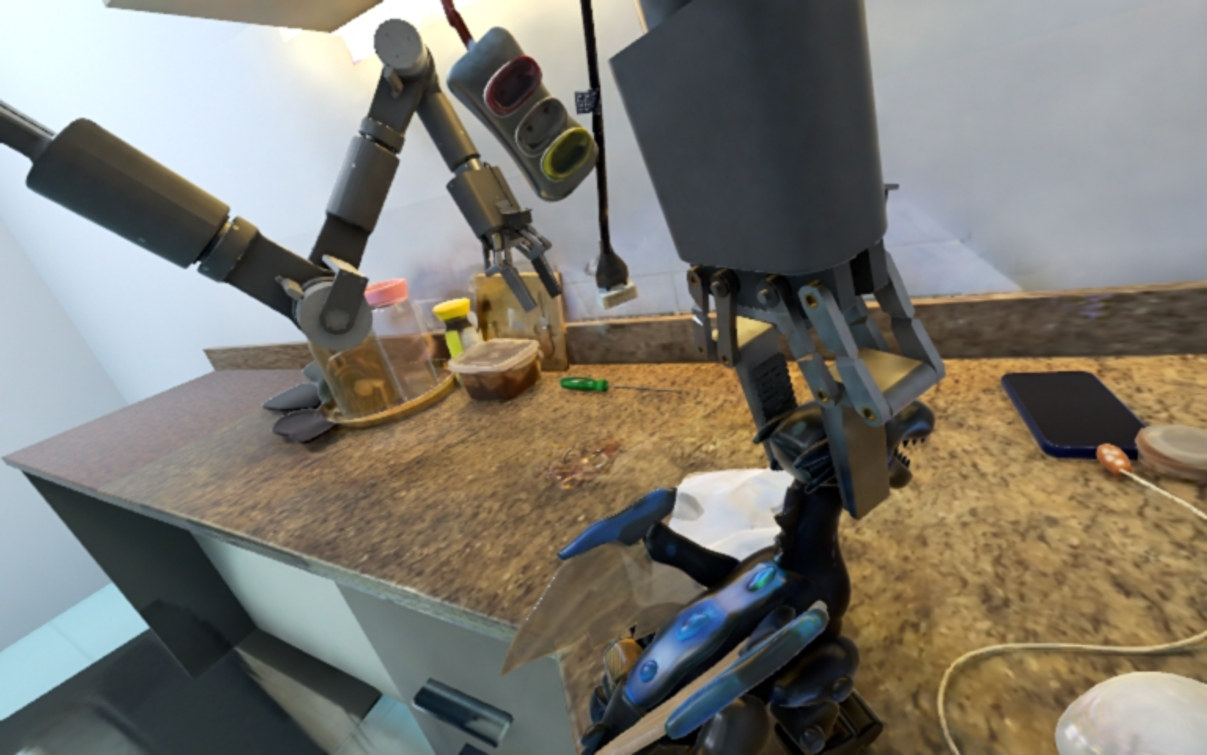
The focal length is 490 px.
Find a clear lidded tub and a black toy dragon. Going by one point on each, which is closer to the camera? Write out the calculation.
Clear lidded tub: pixel (502, 392), depth ≈ 79.1 cm
Black toy dragon: pixel (670, 683), depth ≈ 22.1 cm
Comparison: 22.1 < 79.1
Closer: black toy dragon
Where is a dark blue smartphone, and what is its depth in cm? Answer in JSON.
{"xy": [1074, 400], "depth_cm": 46.7}
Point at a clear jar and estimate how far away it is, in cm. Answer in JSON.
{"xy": [399, 353], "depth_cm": 84.2}
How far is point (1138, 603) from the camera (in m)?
0.298
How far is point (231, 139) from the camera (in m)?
1.083
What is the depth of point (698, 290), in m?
0.219
